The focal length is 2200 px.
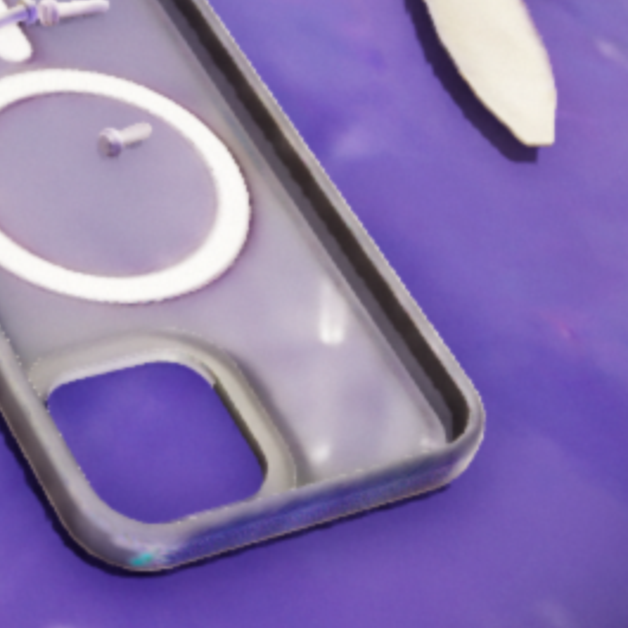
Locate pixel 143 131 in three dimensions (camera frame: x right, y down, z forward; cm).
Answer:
(-3.0, -3.3, 39.2)

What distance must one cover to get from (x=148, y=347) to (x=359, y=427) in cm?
3.7

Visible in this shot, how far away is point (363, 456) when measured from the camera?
0.362 meters

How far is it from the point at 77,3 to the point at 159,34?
1.7 cm

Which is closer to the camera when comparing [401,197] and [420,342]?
[420,342]

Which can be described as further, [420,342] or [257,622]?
[420,342]

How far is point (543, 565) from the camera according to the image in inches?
14.27

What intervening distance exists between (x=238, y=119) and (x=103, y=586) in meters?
0.109

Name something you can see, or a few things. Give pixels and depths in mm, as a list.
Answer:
- clear phone case [356, 399]: 369 mm

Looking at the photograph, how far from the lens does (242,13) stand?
1.420ft

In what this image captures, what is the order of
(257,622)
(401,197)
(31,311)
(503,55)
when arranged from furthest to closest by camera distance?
(503,55) > (401,197) > (31,311) > (257,622)

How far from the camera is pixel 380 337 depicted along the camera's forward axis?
38.1cm

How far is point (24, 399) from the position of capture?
0.336m

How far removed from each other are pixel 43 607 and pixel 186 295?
0.227ft

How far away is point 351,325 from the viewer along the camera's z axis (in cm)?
38.1

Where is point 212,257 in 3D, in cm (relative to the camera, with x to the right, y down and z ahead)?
(-1.8, -1.0, 38.0)

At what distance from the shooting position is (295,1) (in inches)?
17.34

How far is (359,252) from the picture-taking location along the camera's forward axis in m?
0.386
